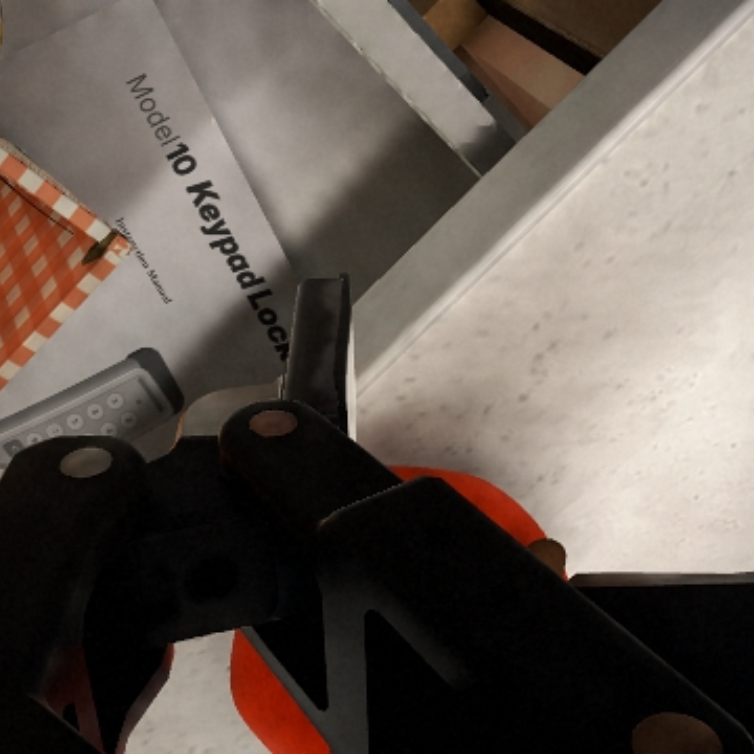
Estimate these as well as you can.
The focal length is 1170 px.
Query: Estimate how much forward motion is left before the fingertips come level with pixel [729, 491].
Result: about 10.5cm
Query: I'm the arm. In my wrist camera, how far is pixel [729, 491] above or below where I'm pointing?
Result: 10.7cm down
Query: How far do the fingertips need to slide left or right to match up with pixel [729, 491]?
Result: 6.4cm right
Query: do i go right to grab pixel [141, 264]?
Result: no
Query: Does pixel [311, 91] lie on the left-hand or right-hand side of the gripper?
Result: left
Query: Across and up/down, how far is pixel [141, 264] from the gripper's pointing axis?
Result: 11.3cm left, 8.6cm down
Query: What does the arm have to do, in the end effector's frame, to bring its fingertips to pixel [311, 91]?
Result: 5.3cm left, 3.2cm down, 24.0cm forward
